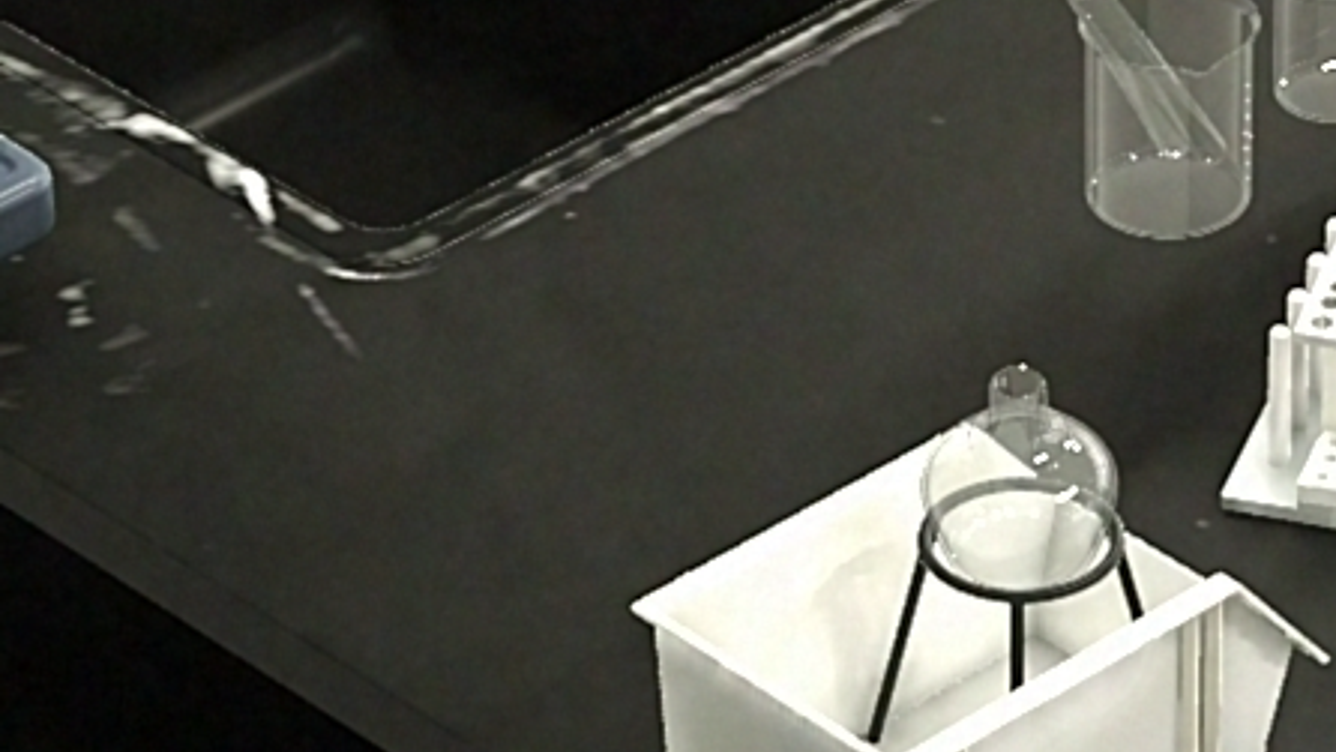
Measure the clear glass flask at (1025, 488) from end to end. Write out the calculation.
Physical span: about 7.3 cm
Opposite edges: (949, 564), (1087, 427)
Apparent span = sqrt((1087 - 949)^2 + (564 - 427)^2) = 194 px
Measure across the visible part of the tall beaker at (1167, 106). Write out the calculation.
Physical span: about 7.1 cm
Opposite edges: (1084, 106), (1251, 106)
Apparent span = 1251 - 1084 = 167 px
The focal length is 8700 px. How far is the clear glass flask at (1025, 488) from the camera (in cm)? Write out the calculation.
Distance = focal length * physical span / apparent span = 8700 * 7.3 / 194 = 327.4 cm
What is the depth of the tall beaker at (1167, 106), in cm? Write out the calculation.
Distance = focal length * physical span / apparent span = 8700 * 7.1 / 167 = 369.9 cm
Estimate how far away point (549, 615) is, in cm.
347.1
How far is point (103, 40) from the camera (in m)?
4.22
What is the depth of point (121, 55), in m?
4.23
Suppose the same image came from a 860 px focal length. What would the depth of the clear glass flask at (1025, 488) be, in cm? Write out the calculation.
Distance = focal length * physical span / apparent span = 860 * 7.3 / 194 = 32.4 cm
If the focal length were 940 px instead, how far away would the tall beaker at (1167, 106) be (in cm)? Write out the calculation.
Distance = focal length * physical span / apparent span = 940 * 7.1 / 167 = 40.0 cm
